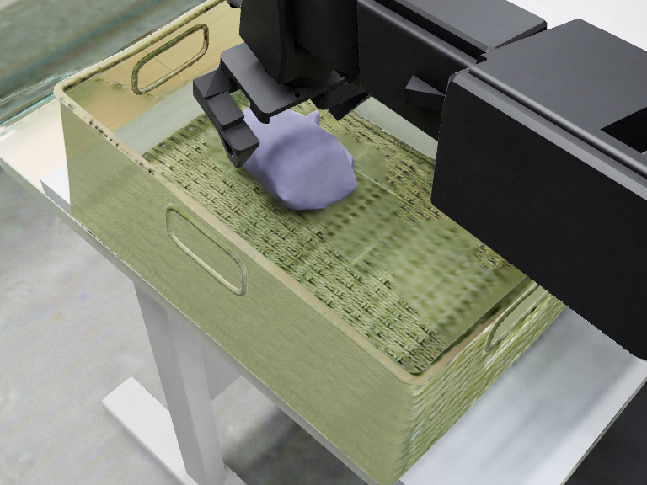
Q: How far are point (335, 315) and point (158, 148) from each other? Give it in millimetres. Use a full sentence.
A: Taking depth into account, point (335, 315) and point (158, 148) are 333 mm apart.
Q: How far from the camera would you say point (597, 124) is? Give it in millimetres. Use a full sentence.
A: Seen from the camera, point (597, 124) lies at a depth of 368 mm.
Q: I'd like to know which is nearer the camera: point (158, 148) or point (213, 460). Use a full sentence.
A: The nearer to the camera, of point (158, 148) and point (213, 460), is point (158, 148).
Q: What distance is there between point (213, 460) and point (607, 257)? Give it in millimetres. Use a full sentence.
A: The 3D distance between point (213, 460) and point (607, 257) comes to 849 mm.
Q: Which is further off, point (335, 315) or point (575, 358)? Use a full sentence.
A: Ranking point (335, 315) and point (575, 358) by depth, the farther comes out as point (575, 358).
